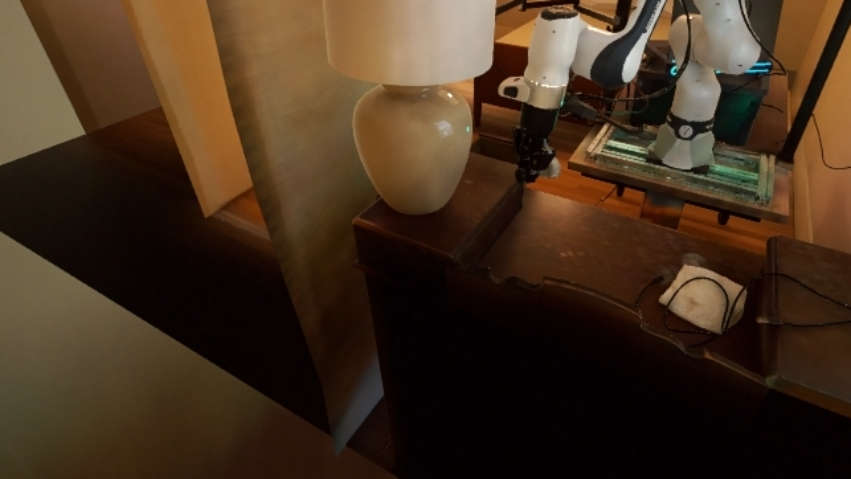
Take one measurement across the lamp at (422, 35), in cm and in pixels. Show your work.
Actual size ~ 27.4 cm
Edges: (326, 45), (493, 29)
Apparent size = sqrt((493 - 326)**2 + (45 - 29)**2) = 168 px
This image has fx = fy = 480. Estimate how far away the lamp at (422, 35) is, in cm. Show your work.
Distance = focal length * actual size / apparent size = 480 * 27.4 / 168 = 78.3 cm
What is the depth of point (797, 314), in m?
0.769
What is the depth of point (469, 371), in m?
1.047
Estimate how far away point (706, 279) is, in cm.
97.1
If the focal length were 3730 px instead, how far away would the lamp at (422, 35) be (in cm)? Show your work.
Distance = focal length * actual size / apparent size = 3730 * 27.4 / 168 = 608.3 cm
